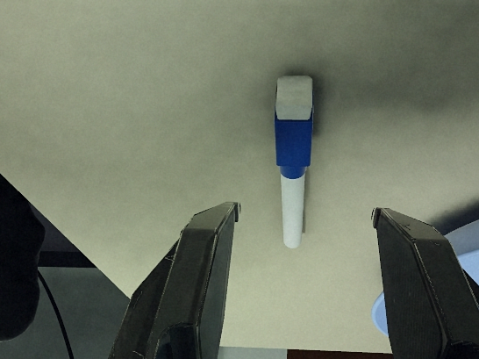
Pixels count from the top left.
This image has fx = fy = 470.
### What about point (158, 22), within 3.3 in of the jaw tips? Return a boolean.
True

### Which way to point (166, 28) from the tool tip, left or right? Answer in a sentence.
From the hand's current position, point (166, 28) is to the left.

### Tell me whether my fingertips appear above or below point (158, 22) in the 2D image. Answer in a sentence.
The fingertips appear below point (158, 22) in the 2D image.

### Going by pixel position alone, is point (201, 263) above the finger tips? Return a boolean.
False.

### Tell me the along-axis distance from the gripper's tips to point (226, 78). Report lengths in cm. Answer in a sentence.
Only counting the approach direction, point (226, 78) is forward of the fingertip plane by 3.6 cm.

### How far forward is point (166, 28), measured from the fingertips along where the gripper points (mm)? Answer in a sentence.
Along the tool axis, point (166, 28) sits beyond the tool tip by 29 mm.

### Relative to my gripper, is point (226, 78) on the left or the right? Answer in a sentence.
With respect to the fingers, point (226, 78) is located on the left.

